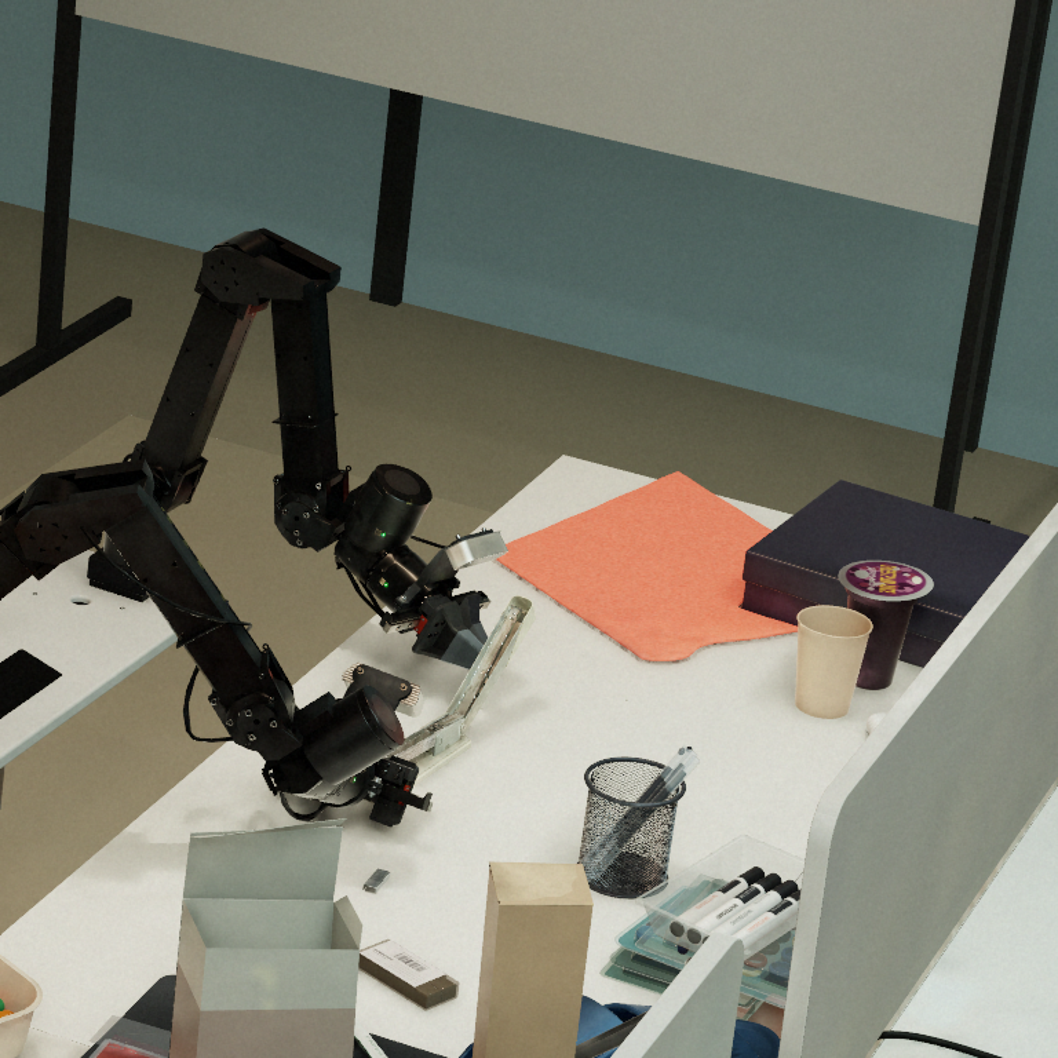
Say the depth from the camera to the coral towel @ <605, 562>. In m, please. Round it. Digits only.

4.2

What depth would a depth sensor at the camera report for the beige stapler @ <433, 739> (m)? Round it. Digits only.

3.8

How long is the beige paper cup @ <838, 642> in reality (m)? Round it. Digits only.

0.1

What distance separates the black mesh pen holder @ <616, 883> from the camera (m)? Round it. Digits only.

3.6

